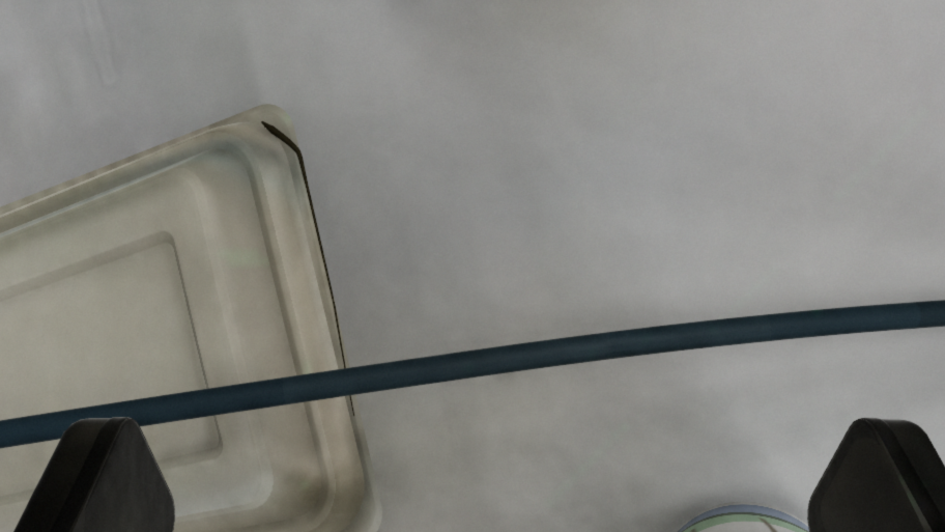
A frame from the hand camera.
gripper pushed 0.1 meters where it points... still short of the dark cable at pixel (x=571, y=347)? True or false? false
Estimate how much forward motion is left before the fingertips come level with the spot at pixel (x=503, y=68). Reply in plain English. That'd be 0.205 meters.
right of the claw: the spot at pixel (x=126, y=350)? True or false? false
Figure out whether the dark cable lies left or right of the hand. Reply in plain English. I'm going with right.
Horizontal alignment with the spot at pixel (x=941, y=162) requires moving which way, left or right? Reply in plain English. right
For the spot at pixel (x=503, y=68), what's the left/right correction for the gripper? Reply in plain English. Just about 0.011 meters right.
